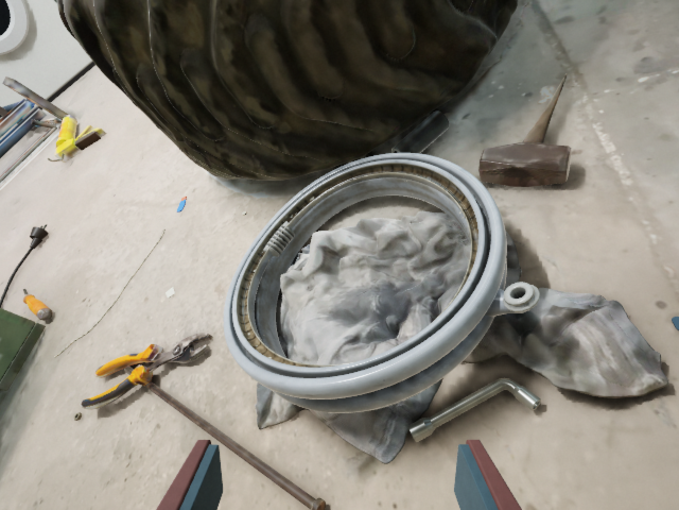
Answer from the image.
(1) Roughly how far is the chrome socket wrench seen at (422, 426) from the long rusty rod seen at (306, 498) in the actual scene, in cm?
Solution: 13.4cm.
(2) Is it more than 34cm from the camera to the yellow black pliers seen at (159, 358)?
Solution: Yes.
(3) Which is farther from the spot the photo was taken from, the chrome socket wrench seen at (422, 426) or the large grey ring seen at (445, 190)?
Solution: The large grey ring.
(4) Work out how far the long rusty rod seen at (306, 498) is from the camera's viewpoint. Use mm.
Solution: 353mm.
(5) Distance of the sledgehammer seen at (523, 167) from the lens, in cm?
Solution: 43.0cm.
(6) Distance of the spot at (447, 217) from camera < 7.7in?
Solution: No.
